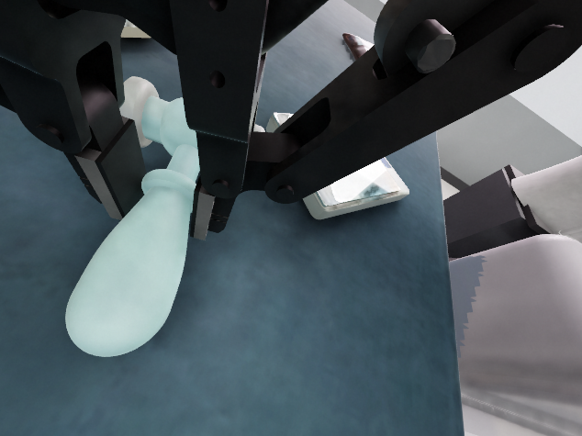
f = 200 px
From where the camera stands, is the spot at (x=49, y=425) or the spot at (x=581, y=204) closer? Reply in plain English. That would be the spot at (x=49, y=425).
Estimate the camera's range to the spot at (x=16, y=337). Reply in plain English. Roughly 63 mm.
Which is at a greater distance from the camera, the spot at (x=93, y=194) or the spot at (x=61, y=164)? Reply in plain English. Farther: the spot at (x=61, y=164)
How far apart are the spot at (x=49, y=425) and the spot at (x=93, y=194) in real space, point to point? Reply in plain English. Around 84 mm, point to point.
